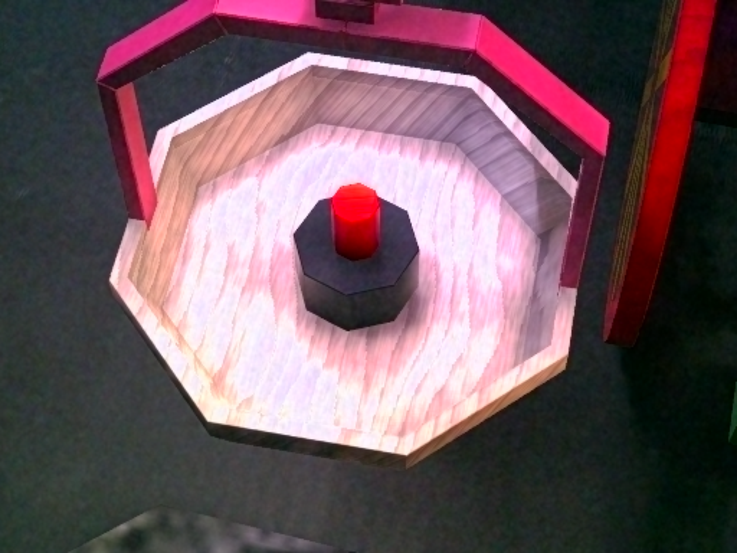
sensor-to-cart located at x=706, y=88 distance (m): 0.385
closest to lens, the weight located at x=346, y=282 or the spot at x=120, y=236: weight located at x=346, y=282
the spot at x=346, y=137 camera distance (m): 0.344
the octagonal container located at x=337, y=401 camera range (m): 0.309
